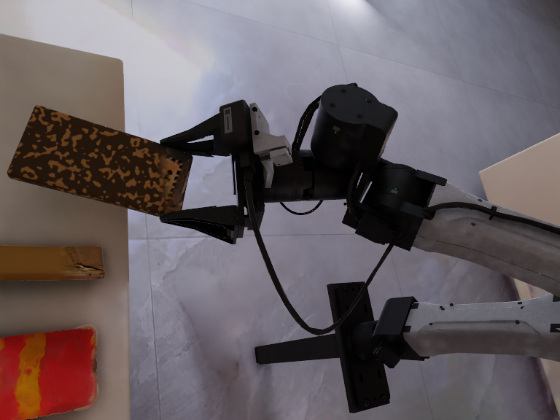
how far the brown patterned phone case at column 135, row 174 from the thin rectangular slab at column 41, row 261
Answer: It's about 12.4 centimeters.
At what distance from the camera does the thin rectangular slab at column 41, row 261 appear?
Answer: That's 39.0 centimeters.
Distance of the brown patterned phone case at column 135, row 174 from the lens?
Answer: About 40.3 centimeters from the camera.
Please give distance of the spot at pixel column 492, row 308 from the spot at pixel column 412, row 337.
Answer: Estimated: 11.1 centimeters.
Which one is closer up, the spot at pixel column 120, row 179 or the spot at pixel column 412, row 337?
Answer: the spot at pixel column 120, row 179
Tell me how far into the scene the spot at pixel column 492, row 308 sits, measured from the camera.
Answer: I'd say 48.3 centimeters.
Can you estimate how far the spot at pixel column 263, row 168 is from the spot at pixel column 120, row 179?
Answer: Around 14.2 centimeters.
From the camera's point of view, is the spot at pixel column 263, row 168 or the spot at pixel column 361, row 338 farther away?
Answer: That's the spot at pixel column 361, row 338.
